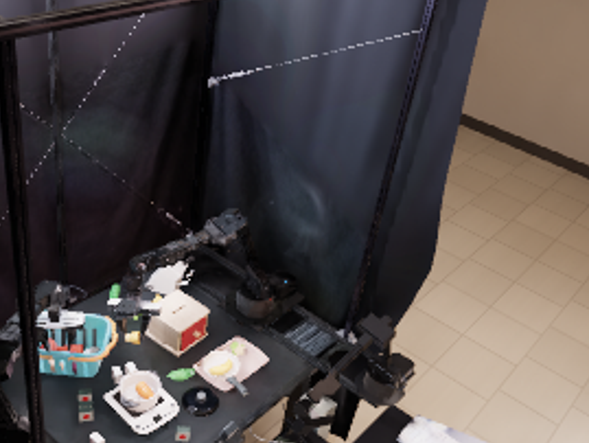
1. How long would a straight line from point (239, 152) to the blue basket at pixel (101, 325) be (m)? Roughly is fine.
0.7 m
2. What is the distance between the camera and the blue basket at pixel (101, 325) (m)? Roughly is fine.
2.1 m
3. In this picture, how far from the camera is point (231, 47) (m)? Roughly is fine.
2.3 m
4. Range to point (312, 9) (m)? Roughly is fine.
2.0 m
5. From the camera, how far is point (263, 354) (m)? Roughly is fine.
2.3 m
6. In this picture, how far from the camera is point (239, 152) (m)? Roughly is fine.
2.4 m
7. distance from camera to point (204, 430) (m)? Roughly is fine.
2.0 m
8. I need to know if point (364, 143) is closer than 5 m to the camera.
yes
